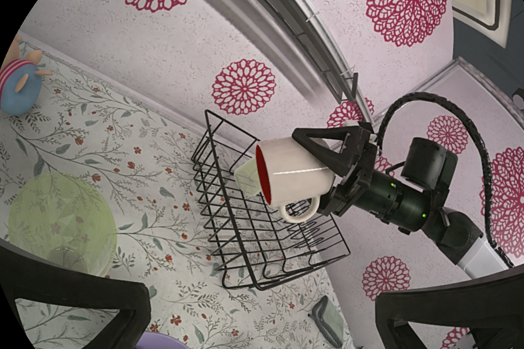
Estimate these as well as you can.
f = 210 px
How far must the jaws travel forward to reach the level of the spot at (168, 176)?
Roughly 28.1 cm
Operator question: is the spot at (360, 133) to the gripper's left in this view?
No
Is the gripper's aim off the black dish rack @ (256, 284) by no more than 3 cm?
No
what sideways move puts the gripper in line with the white cup @ (278, 163)?
0.6 cm right
how much do i slide the jaws over and up or down so they're lined up on the spot at (113, 188)
24.4 cm left and 5.7 cm up
Which one, up or down in the camera frame, makes the tool point straight at the spot at (360, 133)?
Up
